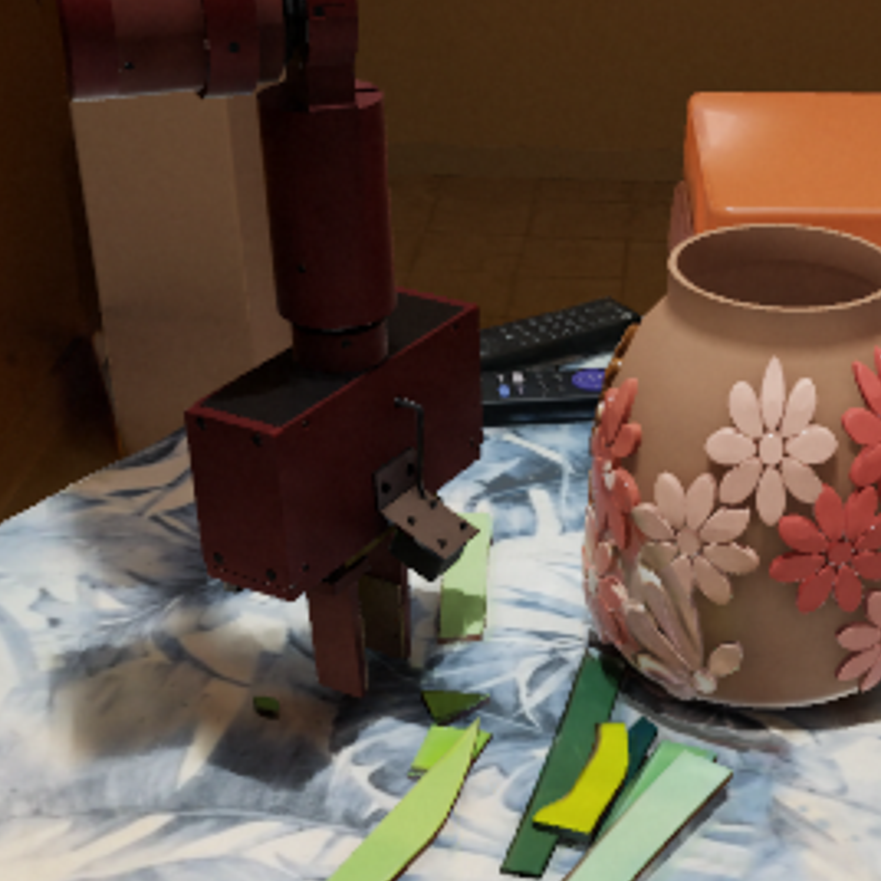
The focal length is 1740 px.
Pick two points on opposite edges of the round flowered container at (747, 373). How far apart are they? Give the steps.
Actual span ≈ 21.5 cm
Opposite edges: (757, 706), (787, 223)
Span in the image = √((787 - 757)² + (706 - 223)²) = 484 px
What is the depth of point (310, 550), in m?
0.677
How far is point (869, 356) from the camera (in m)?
0.711
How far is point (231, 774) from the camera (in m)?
0.732
